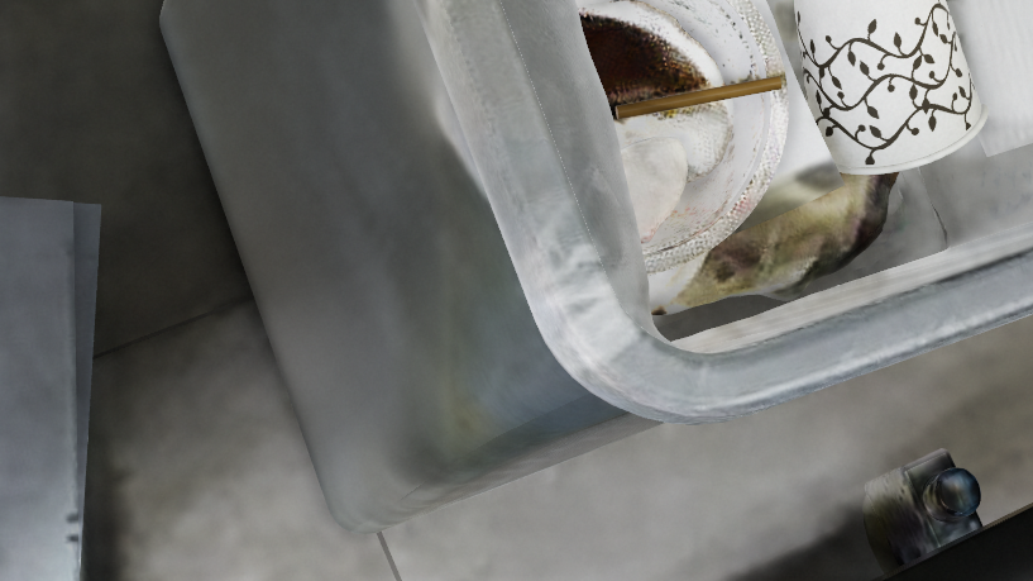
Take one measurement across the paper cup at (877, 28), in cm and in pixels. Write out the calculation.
True span ≈ 7.2 cm
Endpoints: (800, 57), (946, 3)
Span in pixels = sqrt((946 - 800)^2 + (57 - 3)^2) = 156 px
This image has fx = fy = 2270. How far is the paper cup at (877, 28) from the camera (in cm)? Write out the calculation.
Depth = focal length * true span / span in pixels = 2270 * 7.2 / 156 = 104.8 cm
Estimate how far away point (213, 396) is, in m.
1.256
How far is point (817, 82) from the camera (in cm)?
104.9
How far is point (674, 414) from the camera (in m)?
0.759
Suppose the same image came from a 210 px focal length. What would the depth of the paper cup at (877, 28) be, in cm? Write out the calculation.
Depth = focal length * true span / span in pixels = 210 * 7.2 / 156 = 9.7 cm
